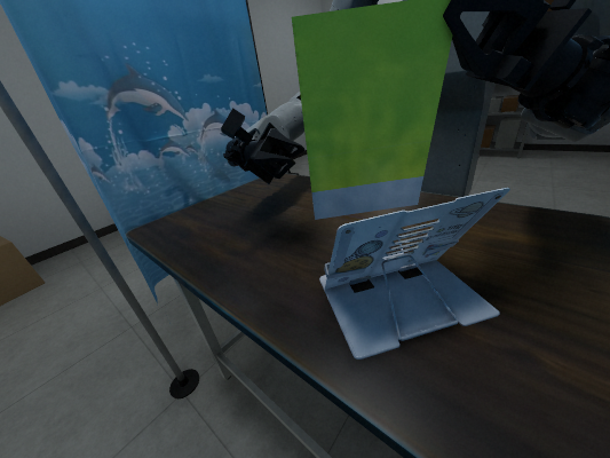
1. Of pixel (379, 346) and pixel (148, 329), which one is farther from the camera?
pixel (148, 329)
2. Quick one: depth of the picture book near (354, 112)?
11.5 inches
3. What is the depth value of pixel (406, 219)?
10.7 inches
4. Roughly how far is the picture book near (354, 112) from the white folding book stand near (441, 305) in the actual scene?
11.4 inches
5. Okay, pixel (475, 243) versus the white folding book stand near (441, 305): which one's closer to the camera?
the white folding book stand near (441, 305)
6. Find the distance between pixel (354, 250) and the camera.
12.2 inches
